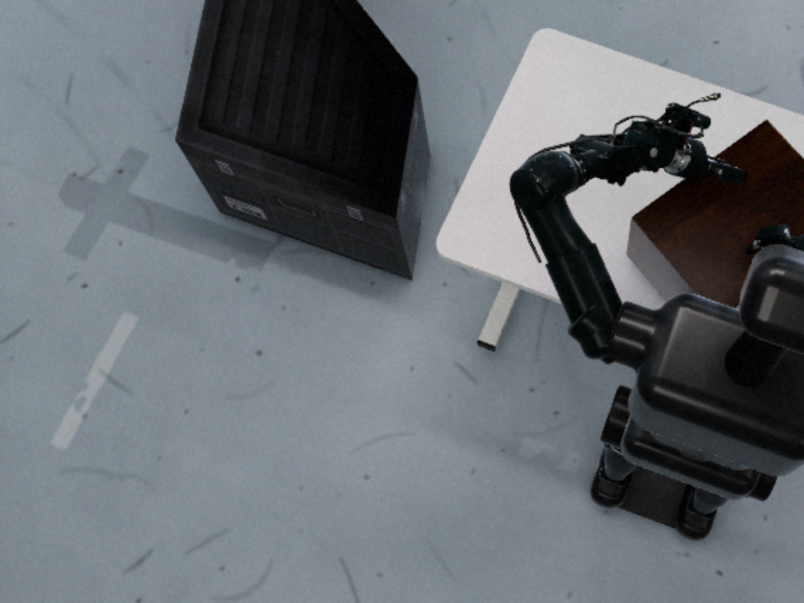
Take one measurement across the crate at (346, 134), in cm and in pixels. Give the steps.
Real size ~ 58.1 cm
Edges: (196, 38), (419, 85)
Size in pixels = sqrt((419 - 196)**2 + (85 - 38)**2) = 228 px
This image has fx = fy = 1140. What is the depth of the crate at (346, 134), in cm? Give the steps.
Distance from the camera = focal length * real size / size in pixels = 1140 * 58.1 / 228 = 290.5 cm
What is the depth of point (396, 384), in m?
3.035
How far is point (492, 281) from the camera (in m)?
3.146
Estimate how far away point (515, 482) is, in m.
2.947
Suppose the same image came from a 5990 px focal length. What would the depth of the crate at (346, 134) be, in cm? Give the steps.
Distance from the camera = focal length * real size / size in pixels = 5990 * 58.1 / 228 = 1526.4 cm
